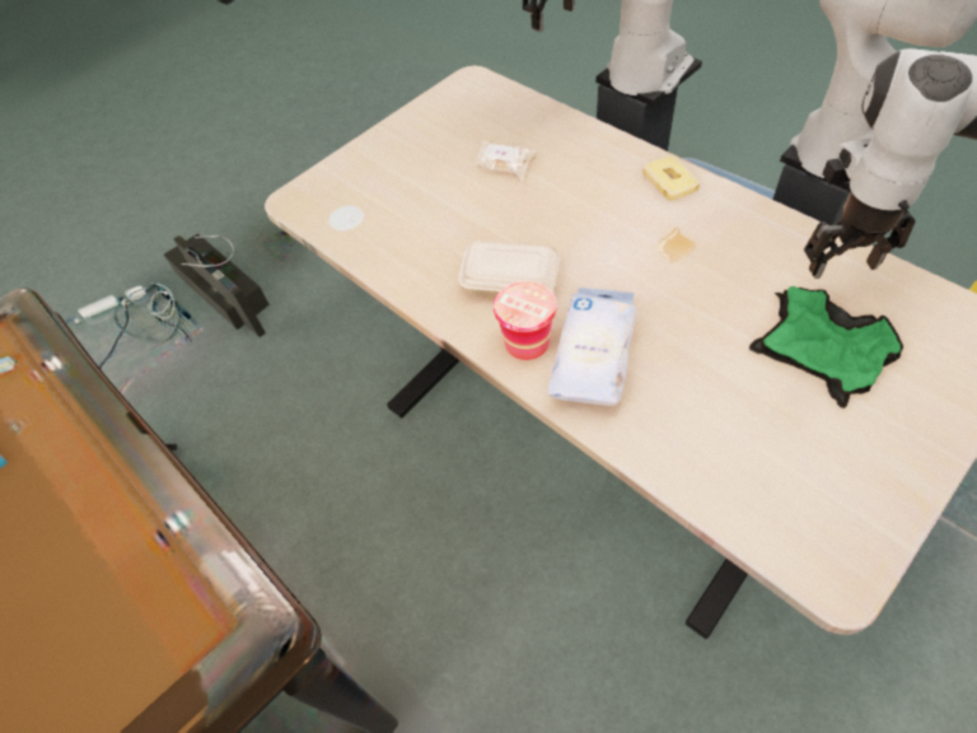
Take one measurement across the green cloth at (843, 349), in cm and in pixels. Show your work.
Real span ≈ 19.7 cm
Edges: (779, 309), (880, 372)
Apparent span = √((880 - 779)² + (372 - 309)²) = 119 px
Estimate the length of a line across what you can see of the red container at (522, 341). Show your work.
Real span ≈ 8.0 cm
Edges: (503, 343), (549, 339)
Apparent span = √((549 - 503)² + (343 - 339)²) = 46 px
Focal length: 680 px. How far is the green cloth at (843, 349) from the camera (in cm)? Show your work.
Distance from the camera = focal length · real span / apparent span = 680 · 19.7 / 119 = 112.6 cm
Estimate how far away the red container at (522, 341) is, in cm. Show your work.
Distance from the camera = focal length · real span / apparent span = 680 · 8.0 / 46 = 118.3 cm
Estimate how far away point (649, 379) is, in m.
1.18
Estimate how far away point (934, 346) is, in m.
1.17
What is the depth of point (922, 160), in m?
0.86
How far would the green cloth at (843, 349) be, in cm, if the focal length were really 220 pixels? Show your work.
Distance from the camera = focal length · real span / apparent span = 220 · 19.7 / 119 = 36.4 cm
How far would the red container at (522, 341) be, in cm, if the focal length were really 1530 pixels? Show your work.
Distance from the camera = focal length · real span / apparent span = 1530 · 8.0 / 46 = 266.1 cm
